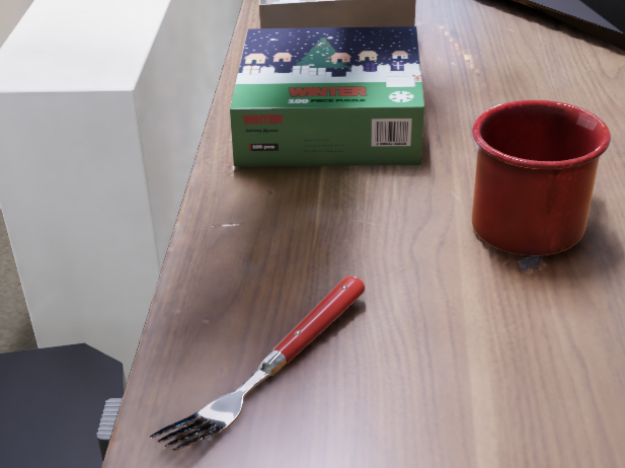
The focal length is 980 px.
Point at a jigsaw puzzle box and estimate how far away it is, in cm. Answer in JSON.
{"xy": [290, 105], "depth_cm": 78.3}
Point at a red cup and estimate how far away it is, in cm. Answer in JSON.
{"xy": [519, 142], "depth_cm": 72.3}
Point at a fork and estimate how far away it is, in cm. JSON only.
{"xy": [228, 404], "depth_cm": 59.6}
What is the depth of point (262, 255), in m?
0.718
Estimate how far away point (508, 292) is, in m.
0.667
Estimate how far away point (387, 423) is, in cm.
57.9
